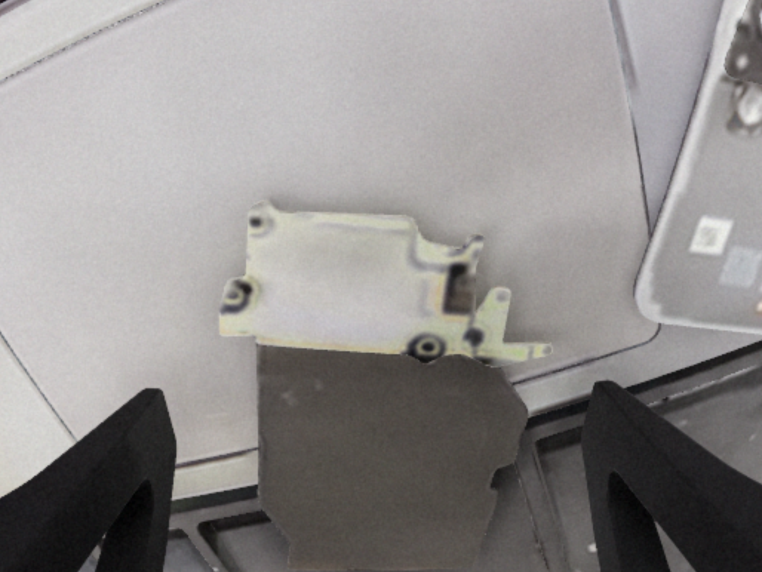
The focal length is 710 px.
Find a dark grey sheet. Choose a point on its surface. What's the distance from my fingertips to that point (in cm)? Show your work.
Where the fingertips would meet: at (379, 418), depth ~ 11.0 cm
Dark grey sheet: at (358, 390), depth ~ 12.6 cm
Forward = object depth - fingertip depth = 12.6 - 11.0 = 1.6 cm
Right of the fingertips ~ -0.4 cm
Down from the fingertips ~ -0.1 cm
Distance = sqrt(forward**2 + right**2 + down**2) = sqrt(1.6**2 + (-0.4)**2 + (-0.1)**2) = 1.7 cm
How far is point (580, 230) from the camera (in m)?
0.11
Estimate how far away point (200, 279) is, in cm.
11.7
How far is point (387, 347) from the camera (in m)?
0.12
